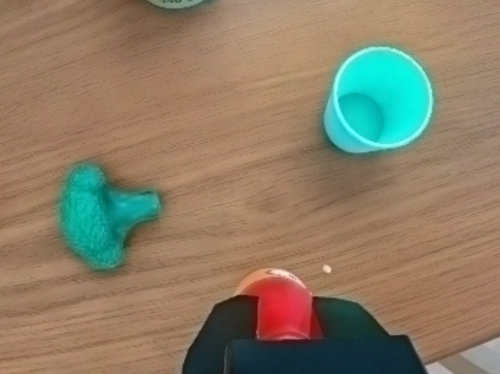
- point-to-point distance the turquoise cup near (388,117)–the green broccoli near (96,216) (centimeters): 17.1
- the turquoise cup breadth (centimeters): 5.0
